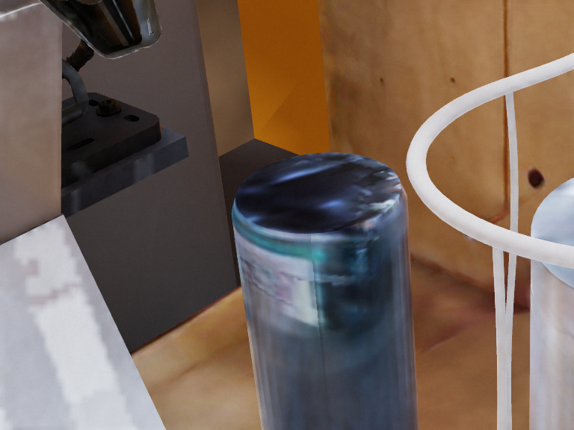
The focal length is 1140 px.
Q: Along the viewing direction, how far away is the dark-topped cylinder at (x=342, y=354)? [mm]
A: 287
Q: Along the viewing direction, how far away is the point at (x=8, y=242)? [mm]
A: 341
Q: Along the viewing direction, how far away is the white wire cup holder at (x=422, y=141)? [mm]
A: 230
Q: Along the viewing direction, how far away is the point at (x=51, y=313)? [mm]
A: 345
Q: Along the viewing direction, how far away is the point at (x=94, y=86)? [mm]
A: 2155
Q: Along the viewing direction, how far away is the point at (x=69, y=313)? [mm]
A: 348
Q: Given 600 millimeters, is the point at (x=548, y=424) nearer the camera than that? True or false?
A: True
